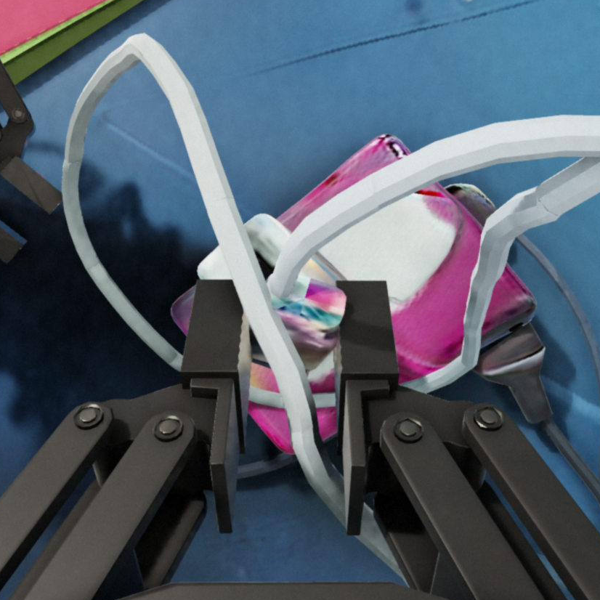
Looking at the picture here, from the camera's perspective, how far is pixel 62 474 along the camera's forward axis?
0.087m

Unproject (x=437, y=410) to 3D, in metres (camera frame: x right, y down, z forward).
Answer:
(0.018, 0.015, 0.098)

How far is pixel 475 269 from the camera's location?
0.120 metres

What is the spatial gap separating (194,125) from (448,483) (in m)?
0.065

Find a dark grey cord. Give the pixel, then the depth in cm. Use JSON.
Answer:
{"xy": [586, 477], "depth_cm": 23.4}

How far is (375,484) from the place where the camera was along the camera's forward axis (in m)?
0.100

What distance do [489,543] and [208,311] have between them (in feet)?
0.164

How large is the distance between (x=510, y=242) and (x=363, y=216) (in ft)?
0.081

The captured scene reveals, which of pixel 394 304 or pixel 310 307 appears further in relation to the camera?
pixel 394 304

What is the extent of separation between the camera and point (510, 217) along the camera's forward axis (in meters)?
0.088

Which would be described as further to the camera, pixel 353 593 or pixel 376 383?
pixel 376 383

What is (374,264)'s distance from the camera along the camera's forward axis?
22.9cm

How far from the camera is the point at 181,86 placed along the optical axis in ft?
0.385

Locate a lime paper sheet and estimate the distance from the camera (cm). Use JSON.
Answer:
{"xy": [20, 49], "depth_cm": 29.3}

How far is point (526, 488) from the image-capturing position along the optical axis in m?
0.085

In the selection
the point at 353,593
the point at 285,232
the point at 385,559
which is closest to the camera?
the point at 353,593

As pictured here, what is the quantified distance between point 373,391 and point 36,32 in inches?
10.17

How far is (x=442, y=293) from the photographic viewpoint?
0.746 ft

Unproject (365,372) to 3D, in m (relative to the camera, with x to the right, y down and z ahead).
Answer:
(0.009, 0.010, 0.098)
